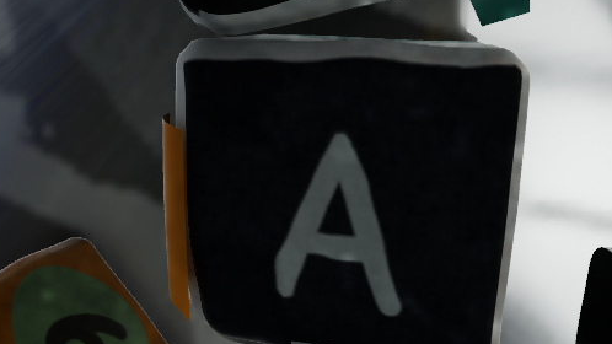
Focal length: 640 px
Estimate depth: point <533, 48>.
20.5 cm
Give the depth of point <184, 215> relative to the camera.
15.6 cm
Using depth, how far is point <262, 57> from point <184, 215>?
4.4 cm
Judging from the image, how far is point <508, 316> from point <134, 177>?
14.4 cm
